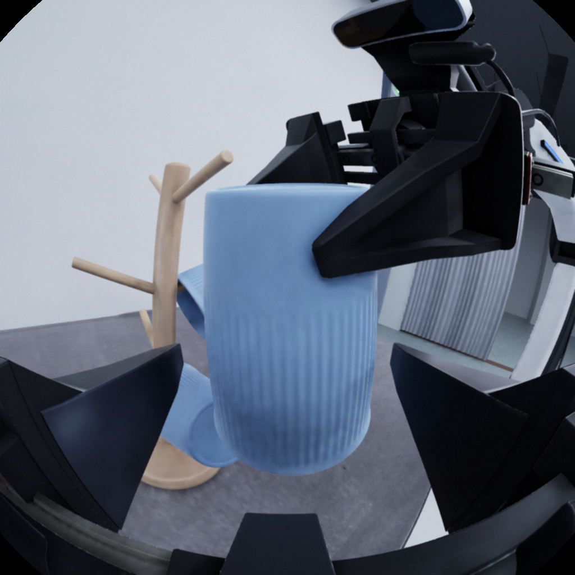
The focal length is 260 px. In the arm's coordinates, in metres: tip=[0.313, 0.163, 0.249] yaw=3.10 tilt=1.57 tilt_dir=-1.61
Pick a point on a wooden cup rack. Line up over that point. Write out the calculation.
Wooden cup rack: pixel (165, 269)
Going straight down, the gripper lands at: (247, 552)
Error right in the picture ≈ -0.110 m
Error up in the picture ≈ 0.122 m
Picture right, in the arm's axes = (cos(yaw), sin(yaw)) = (cos(3.10), sin(3.10)) = (-0.999, 0.042)
Picture up, in the arm's axes = (-sin(yaw), cos(yaw)) = (-0.042, -0.999)
Move = error right * picture right + error up * picture up = -0.110 * (-0.999, 0.042) + 0.122 * (-0.042, -0.999) = (0.105, -0.126) m
New position = tip + move = (0.313, 0.163) + (0.105, -0.126) = (0.418, 0.037) m
Length of the move = sqrt(0.105^2 + (-0.126)^2) = 0.164 m
Lined up to begin with (within 0.02 m)? 0.164 >= 0.02, so no
